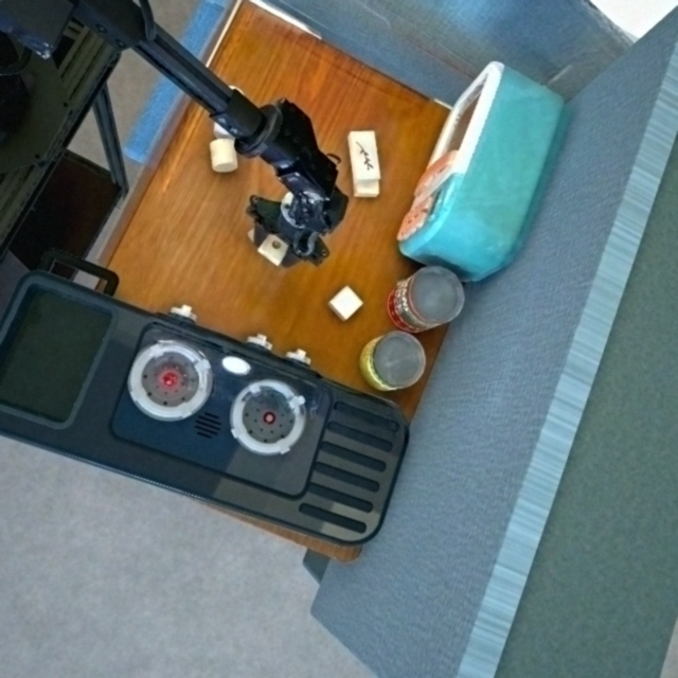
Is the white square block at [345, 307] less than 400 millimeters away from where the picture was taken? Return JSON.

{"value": false}

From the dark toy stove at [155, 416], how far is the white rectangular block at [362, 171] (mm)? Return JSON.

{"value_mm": 382}

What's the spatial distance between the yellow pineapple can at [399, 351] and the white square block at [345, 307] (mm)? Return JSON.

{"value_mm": 86}

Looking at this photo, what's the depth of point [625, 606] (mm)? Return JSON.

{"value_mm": 548}

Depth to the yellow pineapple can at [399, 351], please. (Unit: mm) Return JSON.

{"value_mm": 795}

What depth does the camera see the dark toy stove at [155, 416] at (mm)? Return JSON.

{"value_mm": 730}

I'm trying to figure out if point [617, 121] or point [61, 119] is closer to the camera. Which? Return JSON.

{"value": "point [617, 121]"}

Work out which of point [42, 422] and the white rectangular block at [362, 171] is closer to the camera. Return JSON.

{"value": "point [42, 422]"}

